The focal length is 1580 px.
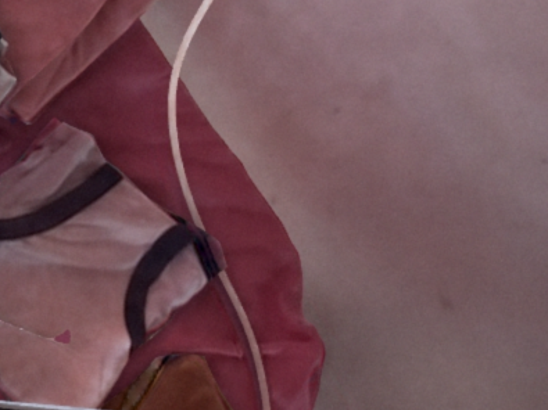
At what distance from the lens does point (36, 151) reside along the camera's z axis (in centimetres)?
129.1

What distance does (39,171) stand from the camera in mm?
1286

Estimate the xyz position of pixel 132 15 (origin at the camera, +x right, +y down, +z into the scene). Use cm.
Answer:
(-12.3, -16.5, 136.8)

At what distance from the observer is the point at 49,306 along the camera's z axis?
49.45 inches

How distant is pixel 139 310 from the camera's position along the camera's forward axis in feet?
4.30

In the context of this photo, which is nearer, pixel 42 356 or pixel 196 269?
pixel 42 356

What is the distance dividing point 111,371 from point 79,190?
0.16 metres

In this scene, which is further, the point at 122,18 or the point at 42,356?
the point at 122,18

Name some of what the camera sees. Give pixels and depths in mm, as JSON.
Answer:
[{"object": "folded pale pink shirt", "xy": [125, 252], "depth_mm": 1313}]

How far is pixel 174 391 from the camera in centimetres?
130.2

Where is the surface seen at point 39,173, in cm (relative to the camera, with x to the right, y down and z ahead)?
(-19.2, -2.6, 128.6)

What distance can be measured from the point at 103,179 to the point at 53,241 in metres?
0.08

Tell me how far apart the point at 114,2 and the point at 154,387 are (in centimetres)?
33.5

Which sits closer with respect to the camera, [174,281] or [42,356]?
[42,356]

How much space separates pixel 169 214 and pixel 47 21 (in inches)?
7.65

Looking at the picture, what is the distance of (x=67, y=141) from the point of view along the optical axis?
130.8 centimetres

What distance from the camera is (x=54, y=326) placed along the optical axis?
49.42 inches

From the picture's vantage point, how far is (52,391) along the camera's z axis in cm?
122.5
